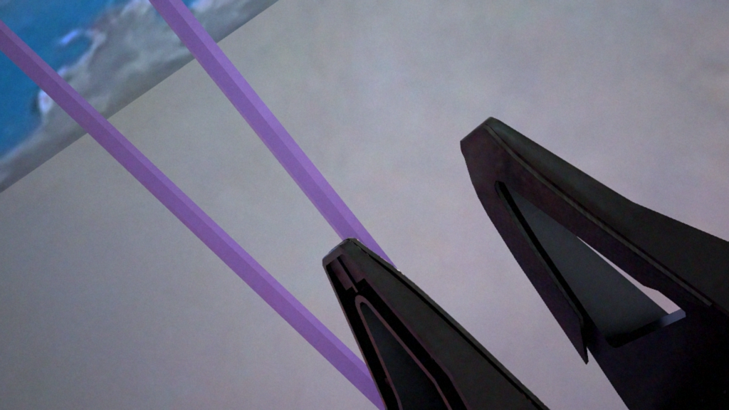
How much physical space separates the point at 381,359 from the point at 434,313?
0.075ft

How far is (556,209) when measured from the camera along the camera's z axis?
0.441m

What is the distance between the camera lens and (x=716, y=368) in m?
0.442

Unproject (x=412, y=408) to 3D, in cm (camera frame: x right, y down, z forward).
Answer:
(1.0, 4.2, 44.1)

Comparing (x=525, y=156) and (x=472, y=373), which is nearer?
(x=472, y=373)

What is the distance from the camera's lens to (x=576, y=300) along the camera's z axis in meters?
0.464

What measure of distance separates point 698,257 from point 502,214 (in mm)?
46

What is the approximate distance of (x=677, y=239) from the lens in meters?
0.433

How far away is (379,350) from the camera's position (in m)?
0.437

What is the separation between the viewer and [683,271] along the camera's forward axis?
43.0 cm

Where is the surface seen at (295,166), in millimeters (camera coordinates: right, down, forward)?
(-15, -8, 465)

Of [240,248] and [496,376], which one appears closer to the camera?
[496,376]

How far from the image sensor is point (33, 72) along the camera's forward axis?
0.551 metres

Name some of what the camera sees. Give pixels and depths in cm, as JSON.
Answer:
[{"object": "purple plastic hanger", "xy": [22, 52], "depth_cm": 55.2}]

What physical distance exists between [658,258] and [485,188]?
43mm

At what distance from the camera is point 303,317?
52.7 cm

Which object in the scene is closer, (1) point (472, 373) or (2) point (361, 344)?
(1) point (472, 373)

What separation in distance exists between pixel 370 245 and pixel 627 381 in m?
0.064
